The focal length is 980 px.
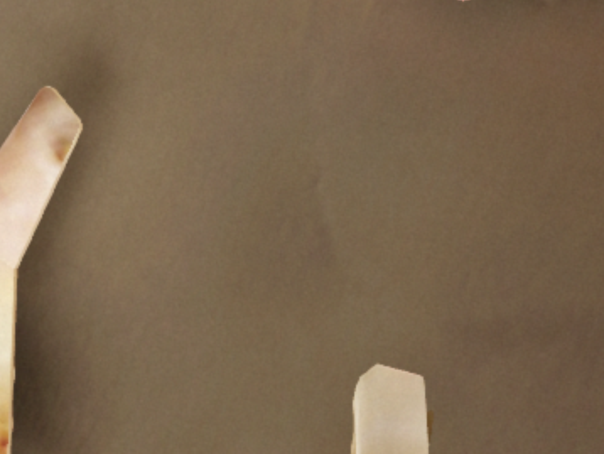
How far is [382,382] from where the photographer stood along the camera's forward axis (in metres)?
0.08

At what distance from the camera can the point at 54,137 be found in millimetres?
136

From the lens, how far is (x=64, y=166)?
137mm

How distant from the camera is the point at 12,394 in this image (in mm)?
138

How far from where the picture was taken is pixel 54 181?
13.7 cm

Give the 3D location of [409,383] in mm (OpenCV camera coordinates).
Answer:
(9, 13, 83)

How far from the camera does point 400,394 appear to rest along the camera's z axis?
0.08 metres

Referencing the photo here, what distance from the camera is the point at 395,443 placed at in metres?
0.08

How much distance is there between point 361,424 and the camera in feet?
0.26

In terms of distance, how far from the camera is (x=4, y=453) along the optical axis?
0.451 feet
